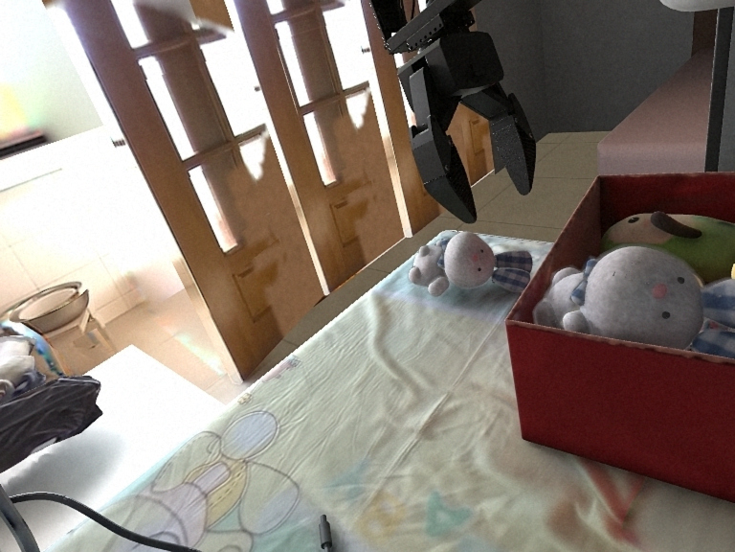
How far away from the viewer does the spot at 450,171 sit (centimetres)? Depth: 40.4 cm.
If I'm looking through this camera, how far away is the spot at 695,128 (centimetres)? Looks like 165.8 cm.
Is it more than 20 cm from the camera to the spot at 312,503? Yes.
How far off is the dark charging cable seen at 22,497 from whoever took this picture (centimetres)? It's roughly 27.9 cm from the lens.
